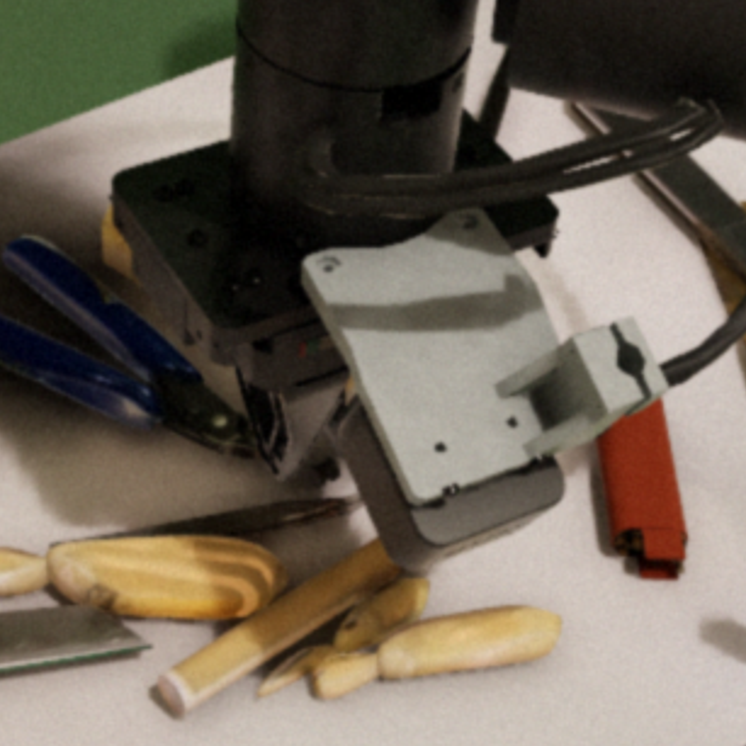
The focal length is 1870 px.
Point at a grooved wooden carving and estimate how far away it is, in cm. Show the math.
Location: (149, 577)
Edges: (127, 537), (127, 614)
Apparent span = 614 - 537 = 77 px
Physical span: about 2.1 cm
Depth = focal length * physical span / apparent span = 1870 * 2.1 / 77 = 51.0 cm
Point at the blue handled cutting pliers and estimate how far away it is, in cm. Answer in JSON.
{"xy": [176, 387], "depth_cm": 57.4}
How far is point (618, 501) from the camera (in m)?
0.542
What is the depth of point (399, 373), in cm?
43.6
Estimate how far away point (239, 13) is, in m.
0.438
